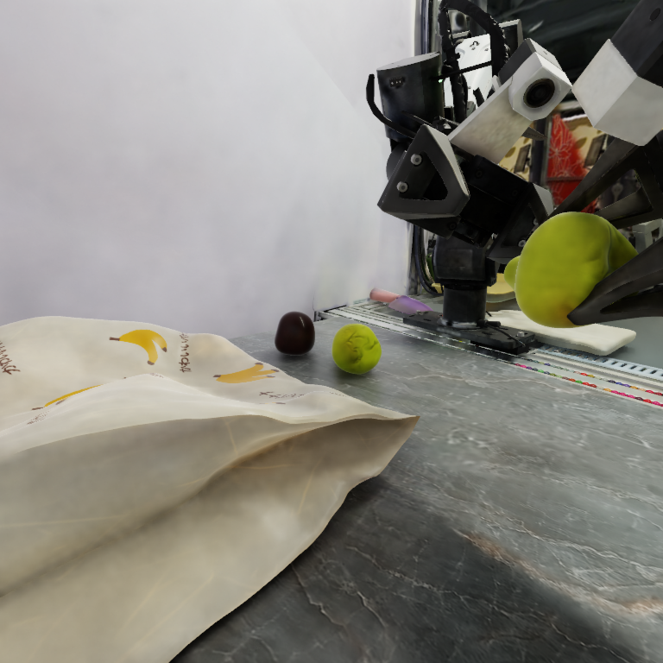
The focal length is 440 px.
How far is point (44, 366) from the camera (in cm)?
36.8
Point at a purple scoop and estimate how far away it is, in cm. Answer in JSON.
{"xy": [395, 299], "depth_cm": 88.6}
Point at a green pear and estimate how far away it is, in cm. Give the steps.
Pixel: (541, 265)
Edge pixels: (526, 241), (593, 287)
Apparent span = sqrt((593 - 526)**2 + (287 - 241)**2) = 81 px
Physical span ~ 4.8 cm
Distance from the camera = focal length * physical span / apparent span = 440 * 4.8 / 81 = 26.1 cm
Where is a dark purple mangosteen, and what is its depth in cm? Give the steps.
Pixel: (297, 343)
Edge pixels: (294, 310), (294, 355)
Apparent span = 355 - 310 = 45 px
Physical span ~ 6.2 cm
Distance from the camera = focal length * physical span / apparent span = 440 * 6.2 / 45 = 60.6 cm
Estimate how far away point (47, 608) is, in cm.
19.4
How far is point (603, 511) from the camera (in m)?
0.292
